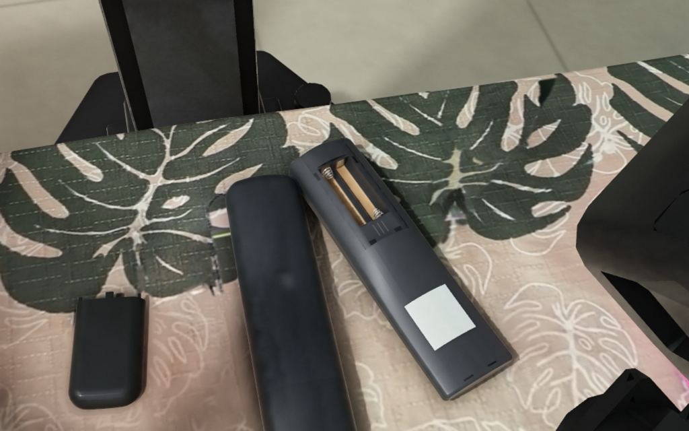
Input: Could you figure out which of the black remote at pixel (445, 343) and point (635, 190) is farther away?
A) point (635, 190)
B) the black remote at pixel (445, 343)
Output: B)
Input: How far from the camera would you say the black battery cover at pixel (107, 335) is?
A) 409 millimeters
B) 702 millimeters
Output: A)
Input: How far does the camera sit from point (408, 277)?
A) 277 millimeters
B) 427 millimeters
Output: B)
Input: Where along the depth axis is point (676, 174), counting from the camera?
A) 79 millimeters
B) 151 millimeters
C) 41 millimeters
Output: B)
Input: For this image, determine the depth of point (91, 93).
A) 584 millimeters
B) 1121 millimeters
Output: B)
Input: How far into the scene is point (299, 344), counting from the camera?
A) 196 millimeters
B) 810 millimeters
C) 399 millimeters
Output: C)
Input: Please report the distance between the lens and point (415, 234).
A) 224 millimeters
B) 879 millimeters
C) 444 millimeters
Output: C)
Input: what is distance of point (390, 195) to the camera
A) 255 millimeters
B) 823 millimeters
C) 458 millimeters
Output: C)
